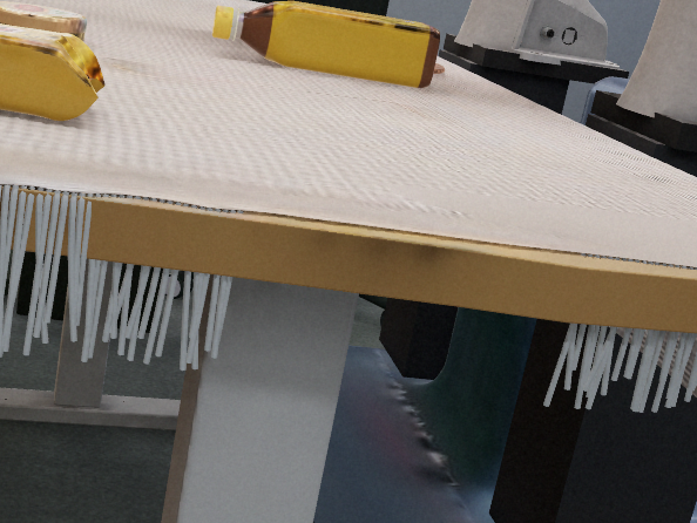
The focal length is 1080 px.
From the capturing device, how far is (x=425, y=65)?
0.998 meters

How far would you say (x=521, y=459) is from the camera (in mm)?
1143

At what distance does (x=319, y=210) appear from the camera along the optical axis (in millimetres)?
487

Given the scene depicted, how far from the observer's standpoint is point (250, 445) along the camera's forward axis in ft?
1.974

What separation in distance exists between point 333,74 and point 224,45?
0.476 feet

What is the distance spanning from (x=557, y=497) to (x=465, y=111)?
1.290 feet

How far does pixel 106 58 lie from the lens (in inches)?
32.84

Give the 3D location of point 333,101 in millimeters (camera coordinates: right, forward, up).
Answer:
(-11, 831, 123)

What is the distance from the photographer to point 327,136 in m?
0.675

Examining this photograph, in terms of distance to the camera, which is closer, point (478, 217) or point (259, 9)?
point (478, 217)

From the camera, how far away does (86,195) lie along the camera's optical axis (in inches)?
17.42

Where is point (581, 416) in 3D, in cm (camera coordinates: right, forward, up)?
(21.6, 103.0, -14.5)

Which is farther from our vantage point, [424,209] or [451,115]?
[451,115]

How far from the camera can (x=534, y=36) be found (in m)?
1.429

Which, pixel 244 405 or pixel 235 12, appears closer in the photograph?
pixel 244 405

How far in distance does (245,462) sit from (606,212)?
242 mm

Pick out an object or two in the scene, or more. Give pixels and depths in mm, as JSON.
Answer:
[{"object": "drink bottle", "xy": [356, 58], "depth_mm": 986}, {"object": "yellow gold snack packet", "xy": [45, 58], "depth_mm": 554}]

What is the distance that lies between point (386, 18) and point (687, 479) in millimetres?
528
